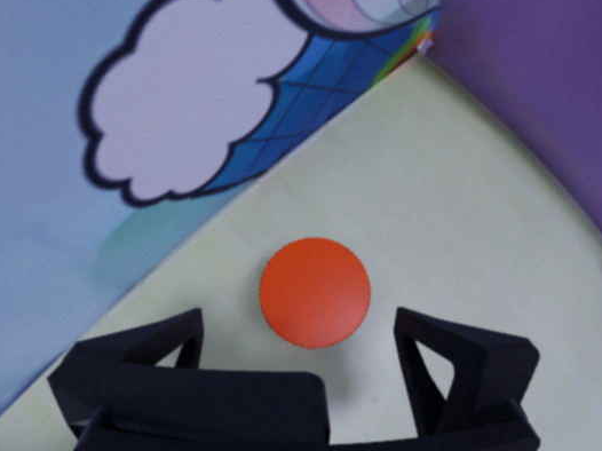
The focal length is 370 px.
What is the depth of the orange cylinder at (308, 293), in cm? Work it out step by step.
Actual span ≈ 5.1 cm
Edges: (261, 303), (369, 281)
Span in the image = √((369 - 261)² + (303 - 281)²) = 110 px
Depth = focal length × actual span / span in the image = 370 × 5.1 / 110 = 17.2 cm
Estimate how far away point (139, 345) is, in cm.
9.6
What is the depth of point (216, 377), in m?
0.082
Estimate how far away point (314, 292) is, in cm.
16.6
